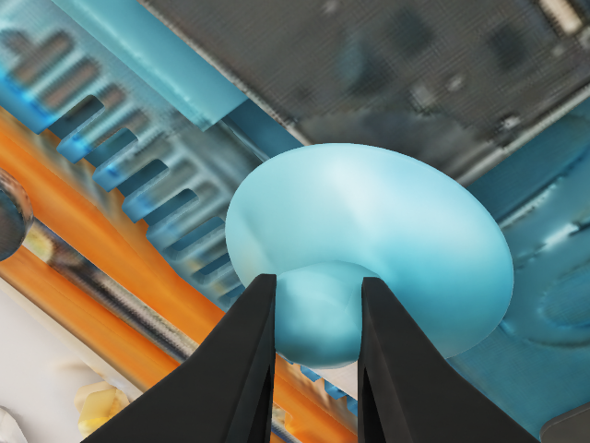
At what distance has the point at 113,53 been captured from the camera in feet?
0.396

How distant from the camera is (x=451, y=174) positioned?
12.7 centimetres

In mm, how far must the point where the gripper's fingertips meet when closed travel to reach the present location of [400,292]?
16

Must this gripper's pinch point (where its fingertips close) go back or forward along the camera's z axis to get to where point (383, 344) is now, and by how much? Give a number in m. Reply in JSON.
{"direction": "back", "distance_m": 0.032}

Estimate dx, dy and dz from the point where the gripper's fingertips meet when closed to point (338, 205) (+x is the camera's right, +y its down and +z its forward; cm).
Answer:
(0.4, -1.7, 0.3)

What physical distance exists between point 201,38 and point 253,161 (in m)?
0.031

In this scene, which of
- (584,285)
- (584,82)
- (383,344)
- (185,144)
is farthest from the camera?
(584,285)

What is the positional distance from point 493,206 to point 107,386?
106 millimetres

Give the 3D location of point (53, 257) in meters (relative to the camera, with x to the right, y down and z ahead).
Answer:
(-0.051, 0.008, 0.150)

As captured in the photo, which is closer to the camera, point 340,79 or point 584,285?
point 340,79

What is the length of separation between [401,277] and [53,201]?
0.068 meters

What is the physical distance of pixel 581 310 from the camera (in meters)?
0.162

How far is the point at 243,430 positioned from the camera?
7.8 centimetres

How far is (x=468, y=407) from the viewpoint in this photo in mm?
71

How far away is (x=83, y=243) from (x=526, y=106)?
88mm

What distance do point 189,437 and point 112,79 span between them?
0.082 meters

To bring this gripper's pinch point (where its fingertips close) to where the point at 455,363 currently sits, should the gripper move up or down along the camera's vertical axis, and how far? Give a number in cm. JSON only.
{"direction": "down", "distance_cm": 2.1}

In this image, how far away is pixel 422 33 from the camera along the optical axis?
11.2cm

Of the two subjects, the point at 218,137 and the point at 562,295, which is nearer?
the point at 218,137

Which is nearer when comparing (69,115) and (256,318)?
(256,318)

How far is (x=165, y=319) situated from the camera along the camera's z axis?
16.0cm

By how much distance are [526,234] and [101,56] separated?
94 mm

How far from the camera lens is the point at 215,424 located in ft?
0.220

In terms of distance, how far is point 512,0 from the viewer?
109 millimetres

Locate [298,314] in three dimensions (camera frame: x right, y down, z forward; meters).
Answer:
(0.001, 0.015, 0.110)

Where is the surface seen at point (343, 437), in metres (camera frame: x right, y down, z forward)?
(0.012, 0.053, 0.174)

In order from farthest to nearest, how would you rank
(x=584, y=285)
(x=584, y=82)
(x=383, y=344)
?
(x=584, y=285) → (x=584, y=82) → (x=383, y=344)
